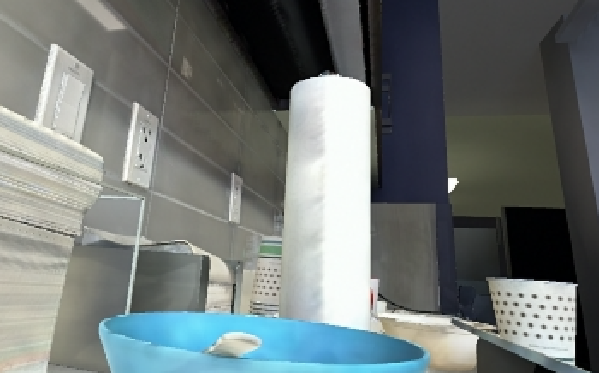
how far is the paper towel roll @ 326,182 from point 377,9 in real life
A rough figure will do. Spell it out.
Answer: Fifty-one centimetres
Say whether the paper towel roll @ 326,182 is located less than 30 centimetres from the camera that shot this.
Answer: Nope
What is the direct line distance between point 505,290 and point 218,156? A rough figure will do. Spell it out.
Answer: Fifty-eight centimetres
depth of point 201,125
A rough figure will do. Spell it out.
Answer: Eighty-two centimetres
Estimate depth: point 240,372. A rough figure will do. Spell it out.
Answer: Seventeen centimetres
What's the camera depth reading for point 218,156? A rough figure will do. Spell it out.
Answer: Ninety-one centimetres
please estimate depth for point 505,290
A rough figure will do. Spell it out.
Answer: Fifty-four centimetres
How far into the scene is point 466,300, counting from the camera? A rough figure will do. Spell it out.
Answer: One hundred ninety-one centimetres
